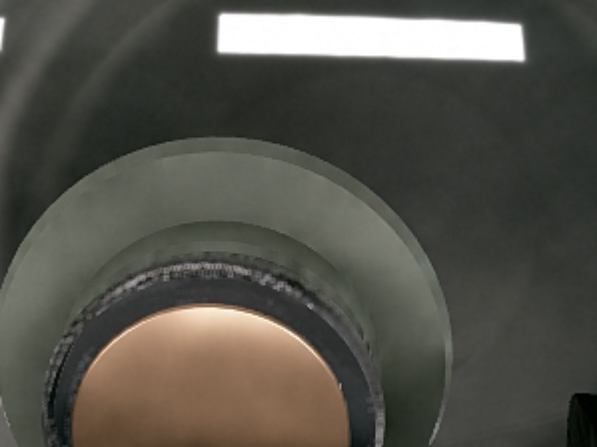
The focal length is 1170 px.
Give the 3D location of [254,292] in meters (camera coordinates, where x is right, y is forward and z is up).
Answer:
(-0.006, 0.155, -0.009)

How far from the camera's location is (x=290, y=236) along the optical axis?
0.17 meters

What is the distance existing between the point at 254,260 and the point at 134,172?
0.03 metres

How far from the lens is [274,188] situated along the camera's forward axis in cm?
17.2

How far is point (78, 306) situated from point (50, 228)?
0.01 metres

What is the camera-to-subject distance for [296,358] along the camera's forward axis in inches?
6.15

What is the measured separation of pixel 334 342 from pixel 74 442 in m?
0.04

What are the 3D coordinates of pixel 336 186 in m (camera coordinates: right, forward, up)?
(0.006, 0.172, 0.005)

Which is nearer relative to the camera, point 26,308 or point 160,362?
point 160,362

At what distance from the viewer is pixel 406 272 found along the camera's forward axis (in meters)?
0.18

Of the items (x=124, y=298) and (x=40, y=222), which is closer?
(x=124, y=298)

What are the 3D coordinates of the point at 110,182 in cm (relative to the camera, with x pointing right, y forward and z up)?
(-2.8, 17.2, 0.6)

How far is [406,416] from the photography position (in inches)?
7.17

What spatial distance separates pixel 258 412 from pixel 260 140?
0.134 ft

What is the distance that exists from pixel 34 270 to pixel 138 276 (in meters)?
0.03

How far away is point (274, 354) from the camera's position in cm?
15.6

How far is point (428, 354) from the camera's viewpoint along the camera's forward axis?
0.589ft

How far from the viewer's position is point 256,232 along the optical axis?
0.17 meters

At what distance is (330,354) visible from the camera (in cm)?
15.7

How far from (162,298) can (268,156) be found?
0.094 ft

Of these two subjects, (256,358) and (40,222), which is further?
(40,222)
